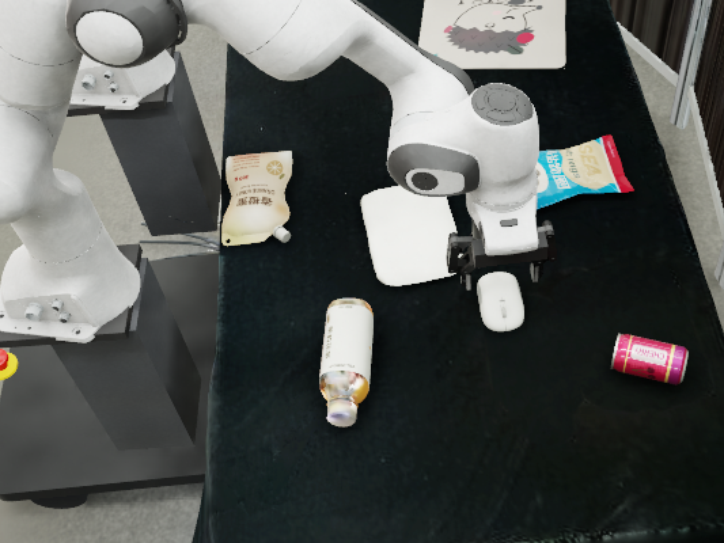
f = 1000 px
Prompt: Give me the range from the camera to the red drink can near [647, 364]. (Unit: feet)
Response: Approx. 4.3 feet

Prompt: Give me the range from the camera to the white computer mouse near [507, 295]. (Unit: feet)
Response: Approx. 4.6 feet

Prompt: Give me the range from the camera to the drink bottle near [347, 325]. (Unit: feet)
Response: Approx. 4.5 feet

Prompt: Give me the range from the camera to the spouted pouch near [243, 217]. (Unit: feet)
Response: Approx. 5.2 feet

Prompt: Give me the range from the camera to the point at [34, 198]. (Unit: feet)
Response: Approx. 4.0 feet

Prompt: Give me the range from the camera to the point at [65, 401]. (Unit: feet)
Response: Approx. 6.9 feet

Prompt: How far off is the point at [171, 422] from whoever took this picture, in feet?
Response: Approx. 5.6 feet

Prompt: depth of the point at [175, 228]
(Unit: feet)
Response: Approx. 6.8 feet

